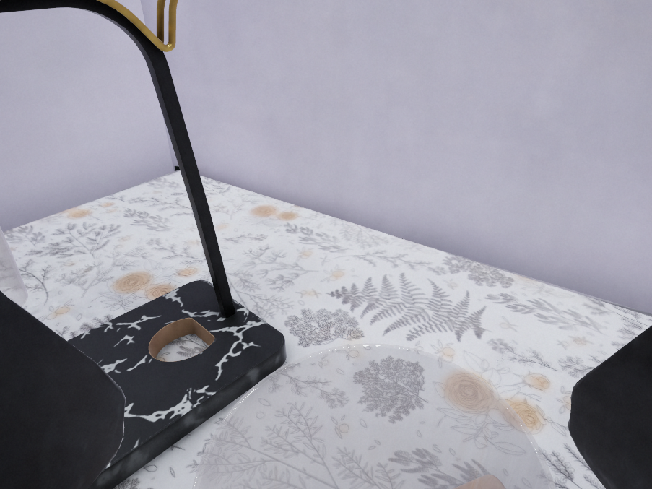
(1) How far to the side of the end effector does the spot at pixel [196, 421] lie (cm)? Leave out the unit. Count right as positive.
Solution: -11.4
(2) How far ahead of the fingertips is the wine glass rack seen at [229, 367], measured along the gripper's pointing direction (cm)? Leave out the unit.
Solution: 24.4
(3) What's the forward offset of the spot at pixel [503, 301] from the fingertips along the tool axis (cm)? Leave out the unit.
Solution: 34.9
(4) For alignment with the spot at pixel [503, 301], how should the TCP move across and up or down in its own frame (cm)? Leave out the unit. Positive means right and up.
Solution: (14.4, -7.3)
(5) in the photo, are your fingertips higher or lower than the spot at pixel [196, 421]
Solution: higher
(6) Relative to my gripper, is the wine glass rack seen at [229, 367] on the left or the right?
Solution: left
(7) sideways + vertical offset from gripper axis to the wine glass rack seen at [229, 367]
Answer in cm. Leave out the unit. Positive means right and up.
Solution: (-9.9, -9.7)
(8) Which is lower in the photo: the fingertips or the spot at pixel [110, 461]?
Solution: the spot at pixel [110, 461]
